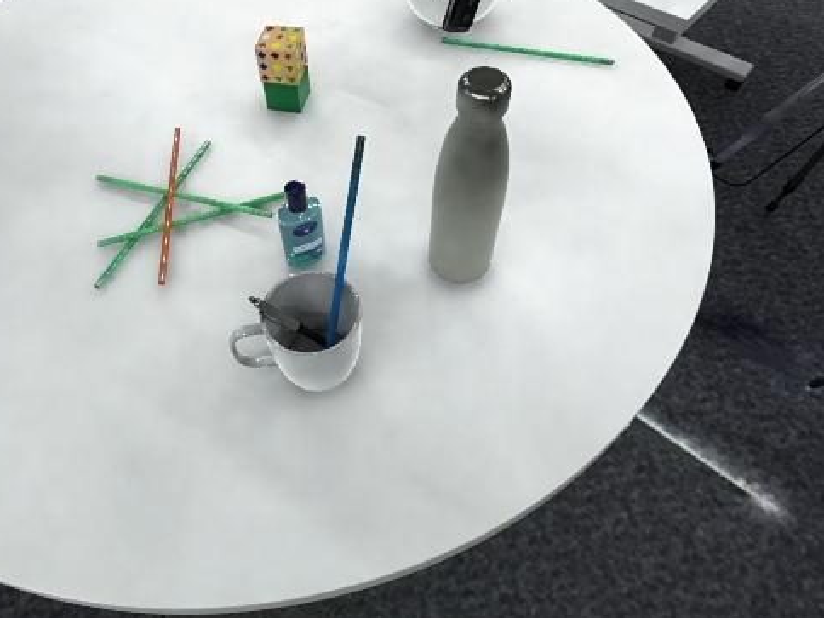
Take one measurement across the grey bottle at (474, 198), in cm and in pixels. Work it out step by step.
True size ≈ 6.8 cm
Opposite edges: (432, 193), (503, 203)
Size in pixels = √((503 - 432)² + (203 - 193)²) = 72 px
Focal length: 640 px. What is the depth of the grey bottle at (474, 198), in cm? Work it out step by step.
Depth = focal length · true size / size in pixels = 640 · 6.8 / 72 = 60.4 cm
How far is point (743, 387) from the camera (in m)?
1.385
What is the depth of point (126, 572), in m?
0.551
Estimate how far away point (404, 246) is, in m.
0.746
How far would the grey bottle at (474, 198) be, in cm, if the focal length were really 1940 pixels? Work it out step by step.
Depth = focal length · true size / size in pixels = 1940 · 6.8 / 72 = 183.2 cm
